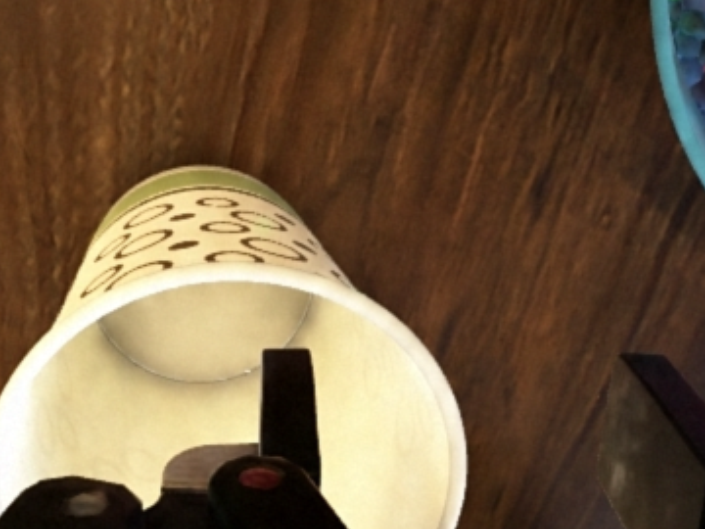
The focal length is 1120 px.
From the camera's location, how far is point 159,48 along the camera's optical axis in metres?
0.282

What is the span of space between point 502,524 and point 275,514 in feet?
0.812

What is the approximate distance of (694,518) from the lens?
139 mm

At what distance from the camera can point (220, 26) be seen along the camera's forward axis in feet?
0.929

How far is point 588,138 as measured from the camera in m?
0.310

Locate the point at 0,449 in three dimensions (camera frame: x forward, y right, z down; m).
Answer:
(0.189, -0.061, 0.032)

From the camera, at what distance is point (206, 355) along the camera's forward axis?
0.306 metres

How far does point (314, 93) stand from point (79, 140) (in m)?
0.061

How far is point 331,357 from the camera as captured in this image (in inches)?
11.13

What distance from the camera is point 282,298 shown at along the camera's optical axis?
0.304 metres

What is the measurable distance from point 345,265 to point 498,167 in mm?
48

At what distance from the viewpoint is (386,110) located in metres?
0.298

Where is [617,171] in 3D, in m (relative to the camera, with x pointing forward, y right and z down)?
(0.315, 0.071, -0.024)

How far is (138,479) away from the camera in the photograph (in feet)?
0.853

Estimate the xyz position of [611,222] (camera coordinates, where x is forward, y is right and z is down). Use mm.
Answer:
(320, 71, -11)

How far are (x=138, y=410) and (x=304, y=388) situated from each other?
147 millimetres

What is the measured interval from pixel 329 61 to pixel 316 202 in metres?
0.037
